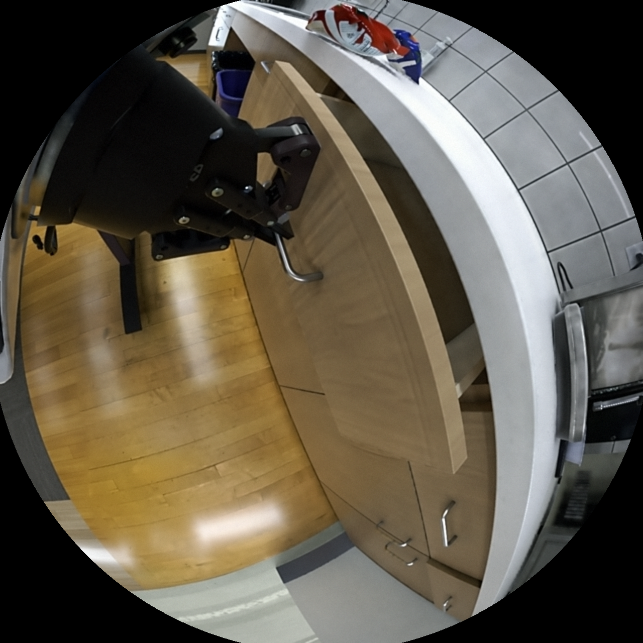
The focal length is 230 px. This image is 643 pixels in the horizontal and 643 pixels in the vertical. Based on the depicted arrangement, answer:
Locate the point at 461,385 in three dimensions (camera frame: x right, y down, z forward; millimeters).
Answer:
(122, 56, 168)

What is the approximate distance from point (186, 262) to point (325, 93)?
81.5 centimetres

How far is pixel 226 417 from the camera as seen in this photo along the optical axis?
0.756m

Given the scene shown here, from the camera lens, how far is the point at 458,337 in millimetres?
323

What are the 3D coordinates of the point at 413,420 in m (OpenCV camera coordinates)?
(0.062, 0.067, 0.136)

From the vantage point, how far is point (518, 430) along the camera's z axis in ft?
0.372

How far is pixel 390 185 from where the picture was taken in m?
0.345

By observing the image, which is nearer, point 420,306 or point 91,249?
point 420,306

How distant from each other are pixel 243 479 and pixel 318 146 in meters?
0.998

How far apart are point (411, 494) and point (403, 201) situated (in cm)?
50.8

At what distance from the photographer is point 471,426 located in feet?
0.599

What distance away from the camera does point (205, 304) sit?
0.808 meters

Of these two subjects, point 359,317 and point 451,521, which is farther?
point 451,521

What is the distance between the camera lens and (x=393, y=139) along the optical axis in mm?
141

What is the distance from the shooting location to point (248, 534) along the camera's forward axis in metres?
0.646

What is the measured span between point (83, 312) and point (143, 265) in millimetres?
339

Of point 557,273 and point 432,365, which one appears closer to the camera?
point 432,365

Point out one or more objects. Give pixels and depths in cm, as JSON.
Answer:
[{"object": "drip tray", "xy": [573, 330], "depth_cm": 14.2}]
